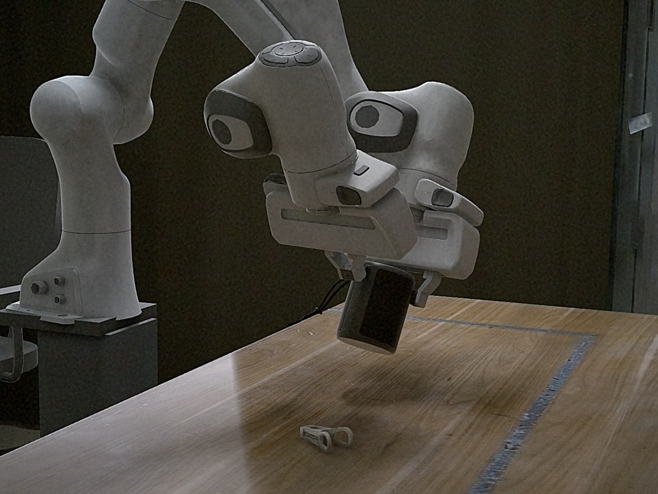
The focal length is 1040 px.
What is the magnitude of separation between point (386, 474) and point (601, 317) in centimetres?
89.6

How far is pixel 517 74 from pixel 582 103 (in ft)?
0.694

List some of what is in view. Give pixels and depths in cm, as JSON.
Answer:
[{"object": "black speaker", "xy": [368, 300], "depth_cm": 129.0}, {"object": "gray clothespin", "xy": [312, 434], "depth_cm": 112.5}]

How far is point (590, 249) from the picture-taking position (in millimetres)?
3076

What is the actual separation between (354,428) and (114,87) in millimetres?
763

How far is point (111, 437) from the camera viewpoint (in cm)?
113.7

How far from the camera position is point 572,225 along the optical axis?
3.087 metres

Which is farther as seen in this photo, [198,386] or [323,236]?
[198,386]

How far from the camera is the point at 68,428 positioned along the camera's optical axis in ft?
3.829

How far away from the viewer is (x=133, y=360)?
67.37 inches

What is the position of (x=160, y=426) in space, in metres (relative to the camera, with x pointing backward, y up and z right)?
(-1.179, -0.203, -0.191)

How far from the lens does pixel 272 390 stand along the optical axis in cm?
133.2

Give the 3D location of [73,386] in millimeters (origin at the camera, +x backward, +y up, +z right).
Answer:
(-1682, -225, -413)

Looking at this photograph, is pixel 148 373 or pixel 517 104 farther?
pixel 517 104

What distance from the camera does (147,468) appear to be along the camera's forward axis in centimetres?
104.3

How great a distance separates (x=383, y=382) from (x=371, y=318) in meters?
0.132

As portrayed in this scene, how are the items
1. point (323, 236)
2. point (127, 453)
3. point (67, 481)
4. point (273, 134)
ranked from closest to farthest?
point (67, 481), point (127, 453), point (273, 134), point (323, 236)

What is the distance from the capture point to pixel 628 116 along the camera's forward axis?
119.10 inches
